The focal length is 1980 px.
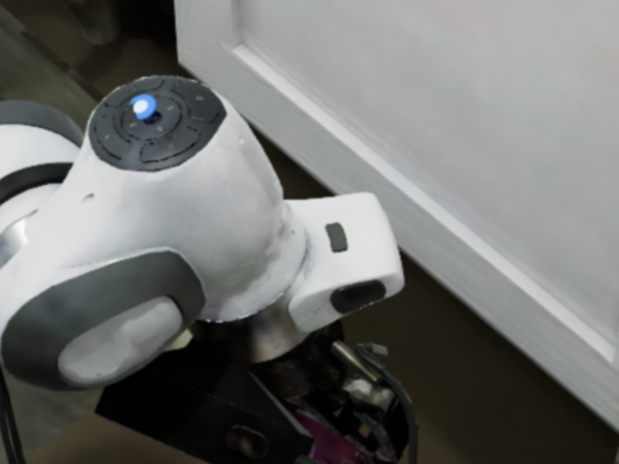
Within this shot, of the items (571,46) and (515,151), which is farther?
(515,151)

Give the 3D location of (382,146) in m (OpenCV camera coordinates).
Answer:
(0.045, -0.053, 1.217)

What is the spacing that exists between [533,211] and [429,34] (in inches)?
4.57

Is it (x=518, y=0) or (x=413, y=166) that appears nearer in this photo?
(x=518, y=0)

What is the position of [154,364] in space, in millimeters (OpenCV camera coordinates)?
(-90, 77, 1144)

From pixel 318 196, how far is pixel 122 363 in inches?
32.38

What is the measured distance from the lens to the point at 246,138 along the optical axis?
103.2 cm

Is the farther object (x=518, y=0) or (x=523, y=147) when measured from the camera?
(x=523, y=147)

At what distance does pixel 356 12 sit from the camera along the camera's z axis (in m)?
1.157

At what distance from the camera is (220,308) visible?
3.559ft

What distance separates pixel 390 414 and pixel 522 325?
0.095 metres

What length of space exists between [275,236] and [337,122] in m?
0.192

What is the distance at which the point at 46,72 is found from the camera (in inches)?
80.02

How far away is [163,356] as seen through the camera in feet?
3.760

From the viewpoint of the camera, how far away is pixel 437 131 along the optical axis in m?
1.158

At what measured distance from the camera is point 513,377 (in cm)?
172.6

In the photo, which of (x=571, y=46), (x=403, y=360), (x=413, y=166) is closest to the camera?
(x=571, y=46)

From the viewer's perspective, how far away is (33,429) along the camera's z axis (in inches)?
76.83

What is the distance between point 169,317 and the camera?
1042 mm

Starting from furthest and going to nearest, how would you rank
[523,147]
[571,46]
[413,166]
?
[413,166], [523,147], [571,46]

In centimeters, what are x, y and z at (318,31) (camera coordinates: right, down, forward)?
(0.6, -12.2, 120.2)

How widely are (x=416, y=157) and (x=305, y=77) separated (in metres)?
0.100

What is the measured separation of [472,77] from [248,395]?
0.713 feet
